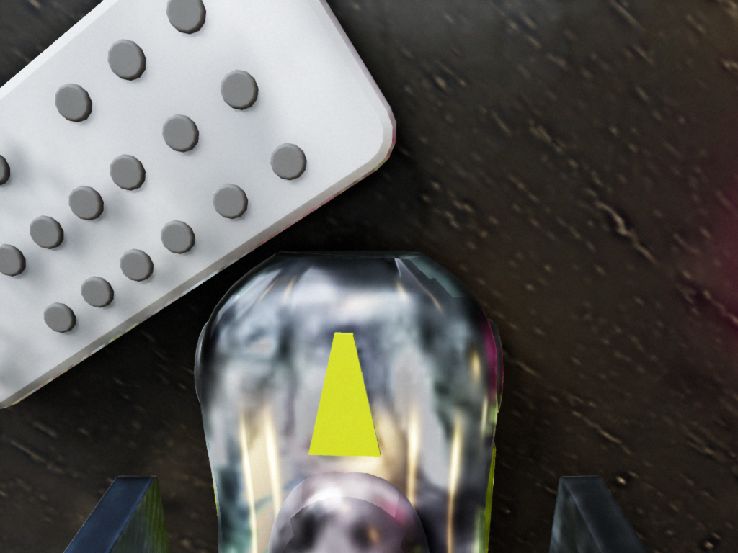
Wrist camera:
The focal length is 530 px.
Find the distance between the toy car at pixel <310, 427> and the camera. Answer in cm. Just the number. 9.0
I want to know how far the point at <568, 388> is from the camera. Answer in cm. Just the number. 10.8
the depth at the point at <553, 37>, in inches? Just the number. 3.4
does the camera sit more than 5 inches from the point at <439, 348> no
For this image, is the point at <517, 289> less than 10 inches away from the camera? yes
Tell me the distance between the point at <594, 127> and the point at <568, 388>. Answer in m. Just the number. 0.051
